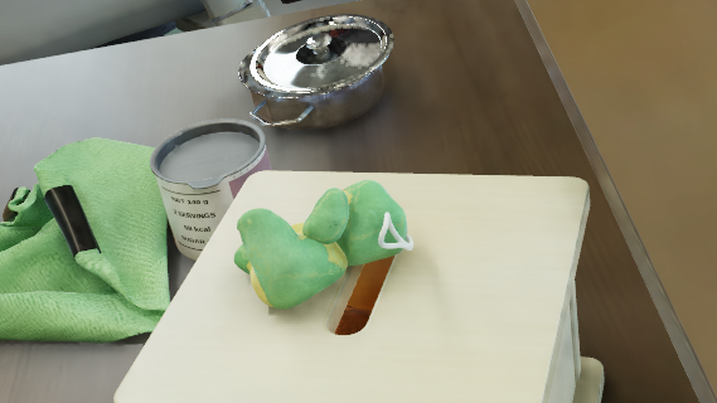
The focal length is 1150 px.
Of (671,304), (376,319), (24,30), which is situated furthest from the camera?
(24,30)

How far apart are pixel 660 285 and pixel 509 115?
0.358 m

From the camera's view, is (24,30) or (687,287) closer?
(687,287)

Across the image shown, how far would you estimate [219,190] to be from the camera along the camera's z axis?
625 millimetres

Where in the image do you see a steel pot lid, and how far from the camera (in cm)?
[337,43], 77.7 cm

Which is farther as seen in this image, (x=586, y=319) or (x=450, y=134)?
(x=450, y=134)

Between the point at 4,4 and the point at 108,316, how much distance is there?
3.311 feet

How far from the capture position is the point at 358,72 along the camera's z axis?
2.432 feet

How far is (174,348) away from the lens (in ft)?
1.392

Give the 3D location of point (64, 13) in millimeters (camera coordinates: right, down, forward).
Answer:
(-367, -235, 1461)

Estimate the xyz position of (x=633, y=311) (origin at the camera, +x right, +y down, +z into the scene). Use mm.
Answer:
(135, 54, 562)

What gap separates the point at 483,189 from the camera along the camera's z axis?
0.474 meters

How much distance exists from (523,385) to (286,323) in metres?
0.095

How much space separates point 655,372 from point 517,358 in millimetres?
162

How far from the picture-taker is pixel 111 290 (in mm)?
646

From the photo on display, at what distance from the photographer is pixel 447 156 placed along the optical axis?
703 mm

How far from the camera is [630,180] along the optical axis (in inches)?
17.06

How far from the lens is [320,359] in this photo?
0.405m
